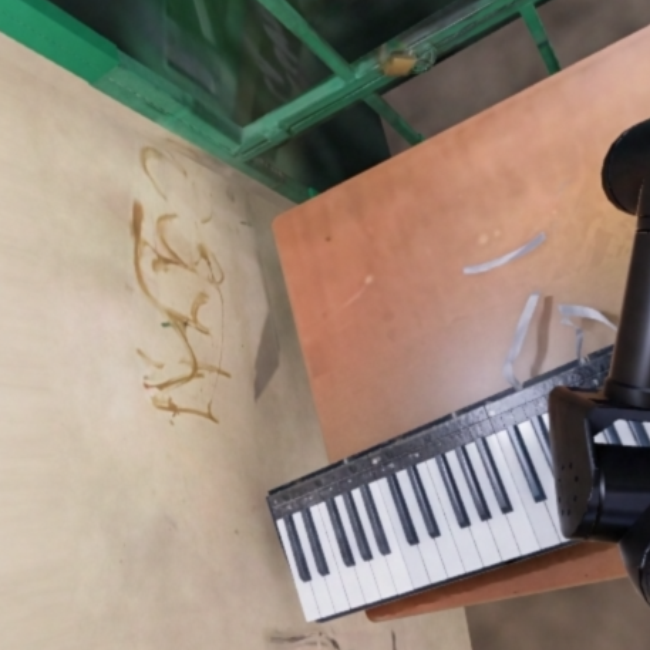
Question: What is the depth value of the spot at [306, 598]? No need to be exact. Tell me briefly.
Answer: The spot at [306, 598] sits about 94 centimetres away.

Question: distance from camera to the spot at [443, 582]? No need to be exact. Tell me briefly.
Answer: Maybe 89 centimetres.

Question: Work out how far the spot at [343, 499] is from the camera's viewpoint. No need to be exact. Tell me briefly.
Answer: Roughly 93 centimetres.

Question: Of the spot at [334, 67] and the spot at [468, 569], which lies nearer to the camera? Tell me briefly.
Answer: The closer one is the spot at [468, 569].

